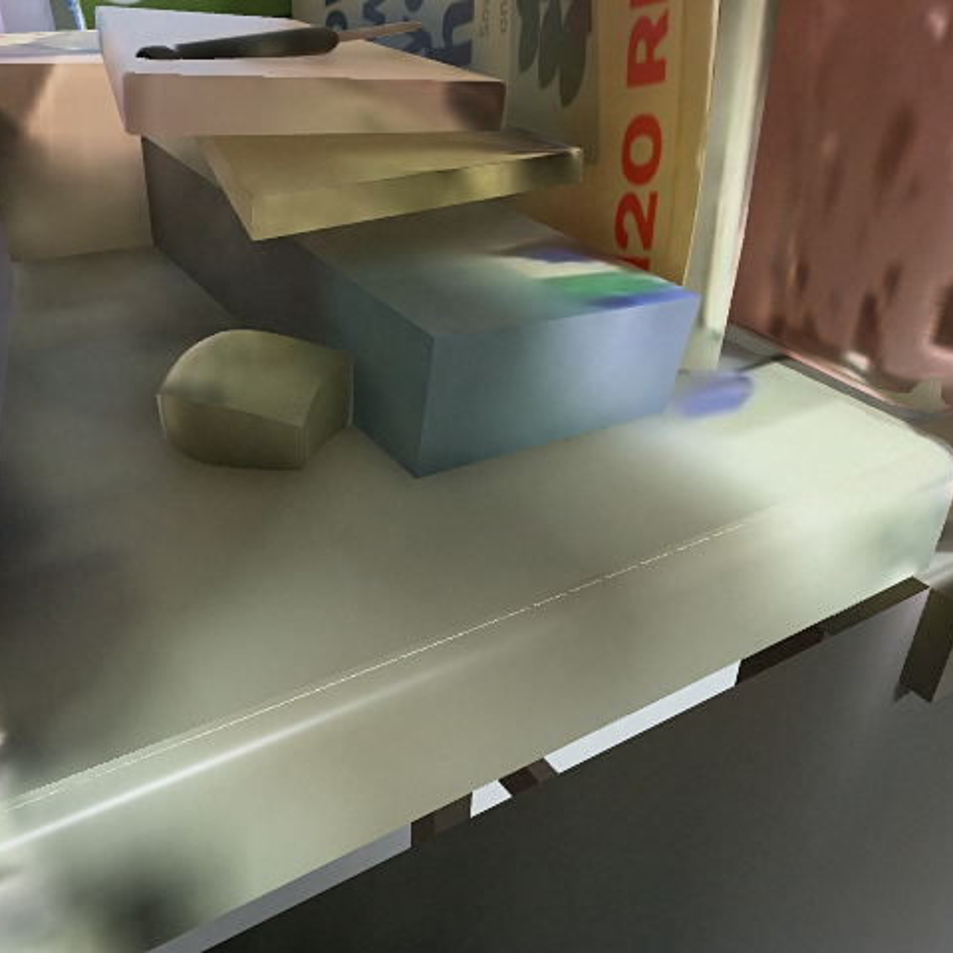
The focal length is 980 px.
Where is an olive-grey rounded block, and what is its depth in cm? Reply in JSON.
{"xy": [211, 394], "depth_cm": 15.3}
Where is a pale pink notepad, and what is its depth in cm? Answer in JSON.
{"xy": [423, 100], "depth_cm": 16.2}
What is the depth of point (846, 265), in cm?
18.7
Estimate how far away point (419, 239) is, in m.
0.185
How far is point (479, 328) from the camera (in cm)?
14.8
